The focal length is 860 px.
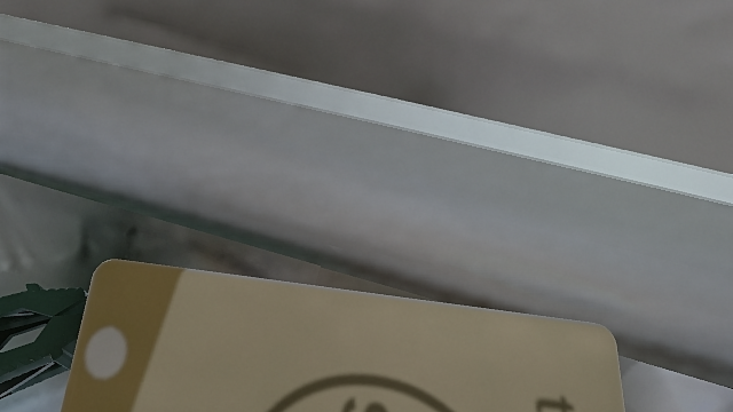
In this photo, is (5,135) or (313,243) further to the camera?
(313,243)

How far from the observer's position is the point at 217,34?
0.677ft

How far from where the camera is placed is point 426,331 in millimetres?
116

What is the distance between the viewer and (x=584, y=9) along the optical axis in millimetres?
196

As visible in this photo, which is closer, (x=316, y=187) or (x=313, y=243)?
(x=316, y=187)

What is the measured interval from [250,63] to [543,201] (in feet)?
0.463

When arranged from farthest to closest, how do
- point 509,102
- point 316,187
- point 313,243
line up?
point 509,102 → point 313,243 → point 316,187

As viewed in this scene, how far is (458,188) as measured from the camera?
0.250 feet

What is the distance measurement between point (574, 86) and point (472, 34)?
0.026 metres

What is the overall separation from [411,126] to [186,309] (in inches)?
2.46

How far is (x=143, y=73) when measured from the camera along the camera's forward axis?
68 mm

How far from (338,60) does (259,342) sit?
0.333 feet

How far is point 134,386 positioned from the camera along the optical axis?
0.109 metres

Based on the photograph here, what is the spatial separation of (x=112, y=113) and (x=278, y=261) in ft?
0.218

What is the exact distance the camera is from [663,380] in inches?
5.44

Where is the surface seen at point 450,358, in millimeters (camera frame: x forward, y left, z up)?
(114, -11, -20)

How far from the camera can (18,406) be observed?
0.147m

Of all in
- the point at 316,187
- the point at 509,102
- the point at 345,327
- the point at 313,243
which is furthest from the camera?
the point at 509,102

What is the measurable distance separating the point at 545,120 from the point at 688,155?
31mm

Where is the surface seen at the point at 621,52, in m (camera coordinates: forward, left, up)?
(0.192, -0.057, 0.035)

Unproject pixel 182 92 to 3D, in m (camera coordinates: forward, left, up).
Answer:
(0.070, 0.015, 0.009)

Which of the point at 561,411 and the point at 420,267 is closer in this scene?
the point at 561,411

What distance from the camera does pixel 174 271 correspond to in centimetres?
11.8
